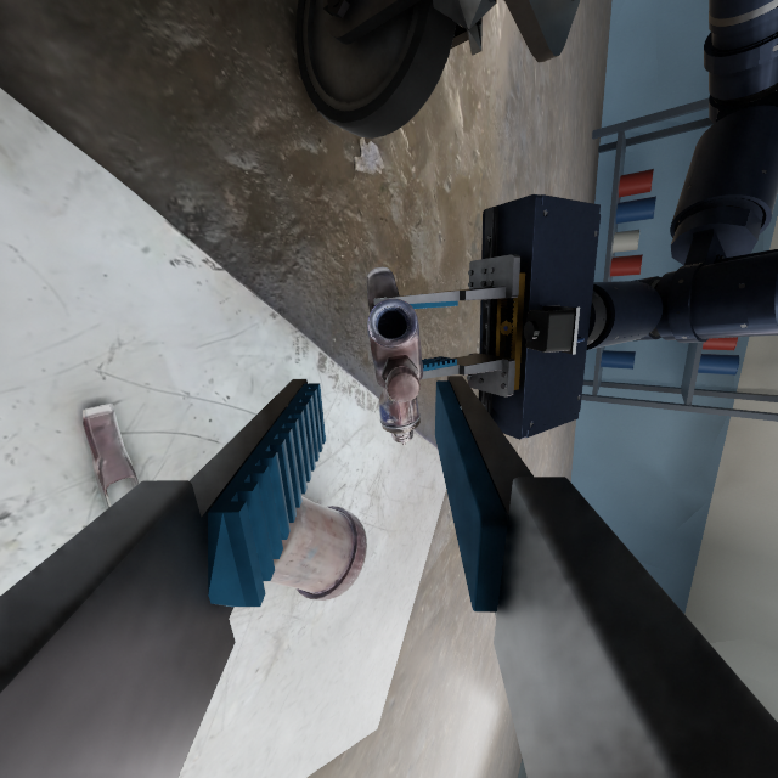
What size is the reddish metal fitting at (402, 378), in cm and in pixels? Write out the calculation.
Actual size ≈ 1.3 cm
Edges: (402, 364), (402, 402)
Apparent size = 402 − 364 = 38 px
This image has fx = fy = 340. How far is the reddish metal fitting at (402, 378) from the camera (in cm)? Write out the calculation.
Depth = focal length × actual size ÷ apparent size = 340 × 1.3 ÷ 38 = 11.6 cm
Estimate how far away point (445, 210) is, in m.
0.658
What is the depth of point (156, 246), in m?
0.266
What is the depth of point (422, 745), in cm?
83.6
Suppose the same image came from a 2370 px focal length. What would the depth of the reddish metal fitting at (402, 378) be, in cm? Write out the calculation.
Depth = focal length × actual size ÷ apparent size = 2370 × 1.3 ÷ 38 = 81.1 cm
